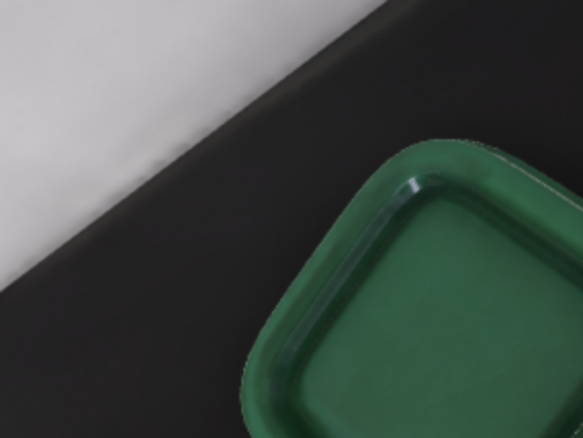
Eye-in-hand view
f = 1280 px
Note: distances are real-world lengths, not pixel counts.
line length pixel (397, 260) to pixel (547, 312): 0.040 m
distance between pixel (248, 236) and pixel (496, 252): 0.104 m
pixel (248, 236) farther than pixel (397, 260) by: 0.073 m
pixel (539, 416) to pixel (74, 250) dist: 0.192 m
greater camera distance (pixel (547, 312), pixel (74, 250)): pixel (74, 250)
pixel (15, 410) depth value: 0.403 m
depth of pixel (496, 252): 0.281 m
